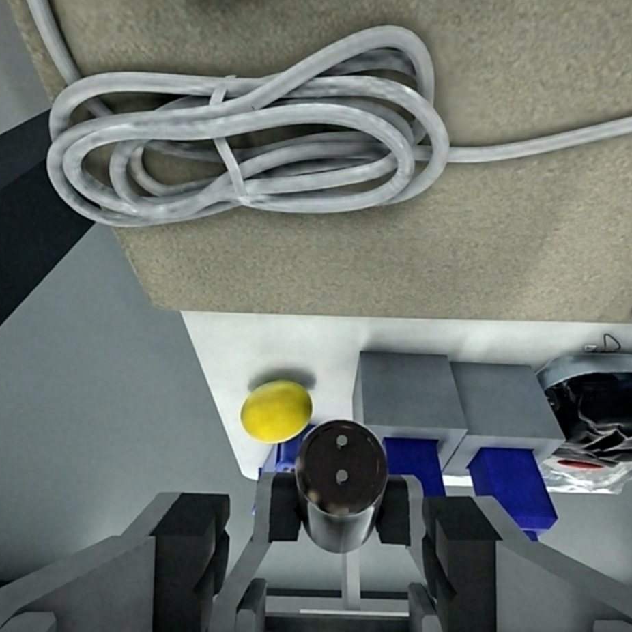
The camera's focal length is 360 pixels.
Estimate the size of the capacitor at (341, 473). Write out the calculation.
Real span: about 4.5 cm
Edge pixels: (341, 419), (341, 553)
Span in the image = 553 - 419 = 134 px
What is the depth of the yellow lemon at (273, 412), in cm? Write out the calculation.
Real span: about 7.6 cm
Edge pixels: (245, 429), (308, 393)
Span in the image = sqrt((308 - 245)^2 + (429 - 393)^2) = 73 px
Distance from the camera = focal length * real span / span in the image = 360 * 7.6 / 73 = 37.5 cm
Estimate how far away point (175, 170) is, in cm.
20.2
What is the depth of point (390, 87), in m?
0.151
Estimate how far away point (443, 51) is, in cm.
16.2
